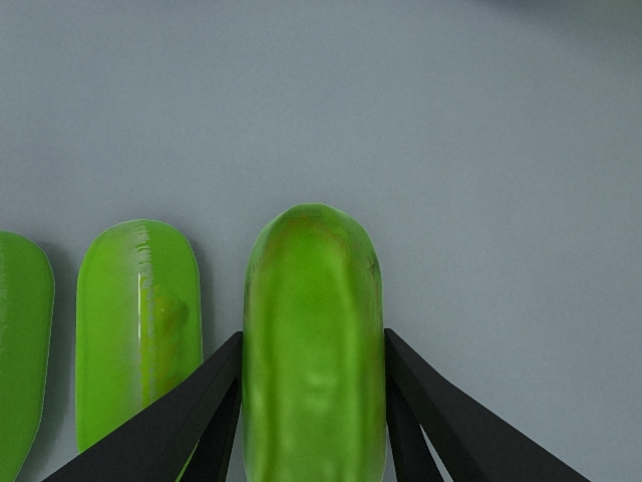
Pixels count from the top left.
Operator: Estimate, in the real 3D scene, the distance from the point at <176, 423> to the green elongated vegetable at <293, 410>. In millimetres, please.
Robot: 32
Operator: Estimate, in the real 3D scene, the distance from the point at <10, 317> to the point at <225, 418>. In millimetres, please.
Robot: 102
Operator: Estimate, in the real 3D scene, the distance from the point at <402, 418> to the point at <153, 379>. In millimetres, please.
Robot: 87
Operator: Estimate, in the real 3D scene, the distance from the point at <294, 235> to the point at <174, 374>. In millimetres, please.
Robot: 75
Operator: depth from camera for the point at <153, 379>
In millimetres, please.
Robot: 111
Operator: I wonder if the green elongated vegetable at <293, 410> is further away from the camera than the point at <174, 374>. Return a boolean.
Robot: false
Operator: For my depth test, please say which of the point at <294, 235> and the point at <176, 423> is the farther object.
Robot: point at <294, 235>
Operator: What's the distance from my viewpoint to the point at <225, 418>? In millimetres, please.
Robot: 92
